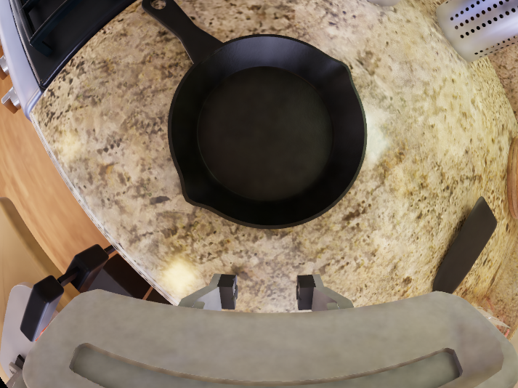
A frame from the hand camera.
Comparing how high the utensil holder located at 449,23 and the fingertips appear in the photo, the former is higher.
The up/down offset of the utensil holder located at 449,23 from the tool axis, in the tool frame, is 0.29 meters up.
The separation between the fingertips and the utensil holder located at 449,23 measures 0.42 meters.
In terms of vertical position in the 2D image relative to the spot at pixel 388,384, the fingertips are further up.
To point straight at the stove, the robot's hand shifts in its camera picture up.
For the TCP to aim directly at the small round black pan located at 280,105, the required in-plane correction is 0.01 meters to the right and 0.12 meters up.
